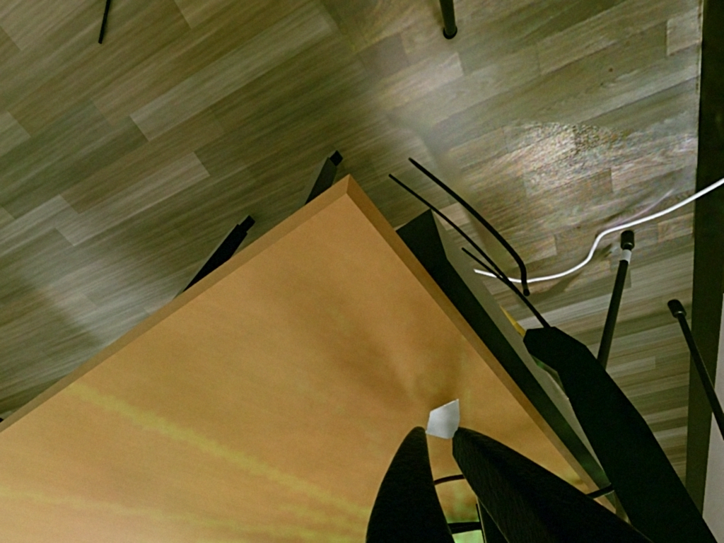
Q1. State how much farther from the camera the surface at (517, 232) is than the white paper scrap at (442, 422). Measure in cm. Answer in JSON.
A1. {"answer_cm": 82}

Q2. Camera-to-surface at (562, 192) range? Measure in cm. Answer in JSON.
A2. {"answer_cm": 89}

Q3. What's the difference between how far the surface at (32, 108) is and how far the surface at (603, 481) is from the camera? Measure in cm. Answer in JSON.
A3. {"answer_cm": 61}

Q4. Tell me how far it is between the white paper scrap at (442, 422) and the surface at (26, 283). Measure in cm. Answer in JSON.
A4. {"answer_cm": 150}

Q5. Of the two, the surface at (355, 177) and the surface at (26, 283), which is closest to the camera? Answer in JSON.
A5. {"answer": "surface at (355, 177)"}

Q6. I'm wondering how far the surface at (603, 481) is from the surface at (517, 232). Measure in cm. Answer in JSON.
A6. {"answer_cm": 82}

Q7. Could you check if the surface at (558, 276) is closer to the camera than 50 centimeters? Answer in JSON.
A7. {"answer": false}

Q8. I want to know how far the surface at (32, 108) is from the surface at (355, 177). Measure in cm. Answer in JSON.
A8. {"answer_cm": 79}

